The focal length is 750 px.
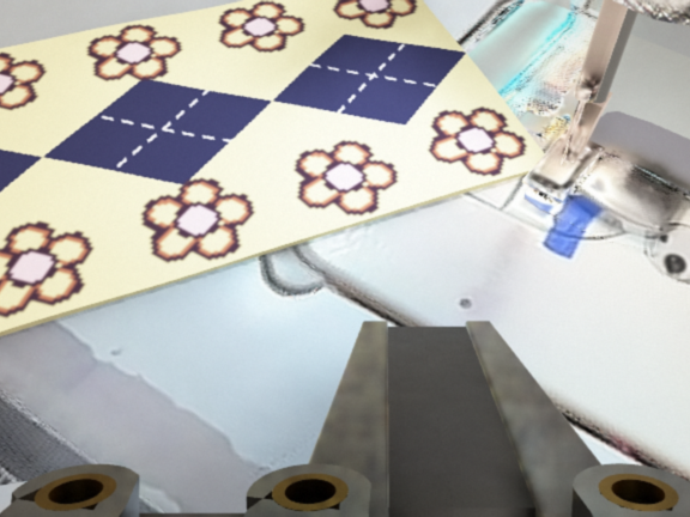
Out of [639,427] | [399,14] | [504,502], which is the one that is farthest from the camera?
[399,14]

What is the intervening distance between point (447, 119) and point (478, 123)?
11 millimetres

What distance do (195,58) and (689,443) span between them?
0.216m

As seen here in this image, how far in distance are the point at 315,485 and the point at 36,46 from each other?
10.88 inches

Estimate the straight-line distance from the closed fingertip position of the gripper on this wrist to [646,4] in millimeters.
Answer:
106

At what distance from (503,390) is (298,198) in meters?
0.158

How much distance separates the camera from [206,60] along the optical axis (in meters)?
0.288

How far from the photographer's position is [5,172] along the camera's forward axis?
251mm

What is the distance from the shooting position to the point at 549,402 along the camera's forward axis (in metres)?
0.090

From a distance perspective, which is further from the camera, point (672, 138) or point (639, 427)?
point (672, 138)

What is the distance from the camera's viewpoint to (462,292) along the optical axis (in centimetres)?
22.5

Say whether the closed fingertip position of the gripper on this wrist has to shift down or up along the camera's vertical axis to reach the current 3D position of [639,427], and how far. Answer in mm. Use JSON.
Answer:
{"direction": "down", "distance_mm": 24}

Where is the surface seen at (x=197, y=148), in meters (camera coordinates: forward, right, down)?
(0.259, -0.050, -0.037)

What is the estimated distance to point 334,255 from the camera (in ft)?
0.766

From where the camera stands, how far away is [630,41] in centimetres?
30.4

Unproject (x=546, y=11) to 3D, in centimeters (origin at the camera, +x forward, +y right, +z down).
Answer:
(31.5, 8.6, -10.6)

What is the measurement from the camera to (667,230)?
24.1 cm

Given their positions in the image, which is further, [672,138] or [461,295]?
[672,138]

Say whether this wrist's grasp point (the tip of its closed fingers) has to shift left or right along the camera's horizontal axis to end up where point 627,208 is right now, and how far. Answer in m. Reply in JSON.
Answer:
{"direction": "right", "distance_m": 0.081}

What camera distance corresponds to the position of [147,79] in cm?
28.1

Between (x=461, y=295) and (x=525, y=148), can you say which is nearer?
(x=461, y=295)

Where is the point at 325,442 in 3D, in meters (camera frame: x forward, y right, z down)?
(0.080, -0.002, 0.020)

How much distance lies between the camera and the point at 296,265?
23.1 centimetres

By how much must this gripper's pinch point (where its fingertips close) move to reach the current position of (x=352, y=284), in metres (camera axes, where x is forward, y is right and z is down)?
(0.100, -0.012, -0.014)

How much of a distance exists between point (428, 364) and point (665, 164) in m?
0.189

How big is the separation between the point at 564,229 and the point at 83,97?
0.176 meters

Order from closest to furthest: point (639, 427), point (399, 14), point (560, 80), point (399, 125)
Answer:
point (639, 427)
point (399, 125)
point (560, 80)
point (399, 14)
